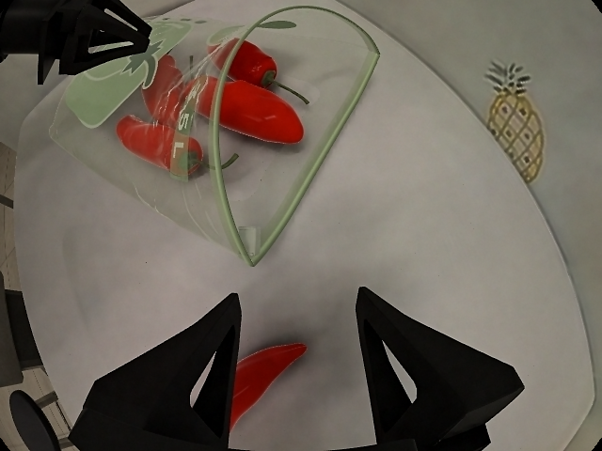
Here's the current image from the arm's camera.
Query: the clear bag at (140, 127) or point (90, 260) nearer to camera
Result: The clear bag at (140, 127) sits closer.
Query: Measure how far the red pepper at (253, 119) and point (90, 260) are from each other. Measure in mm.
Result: The distance is about 204 millimeters.
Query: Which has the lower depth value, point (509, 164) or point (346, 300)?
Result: It's point (346, 300).
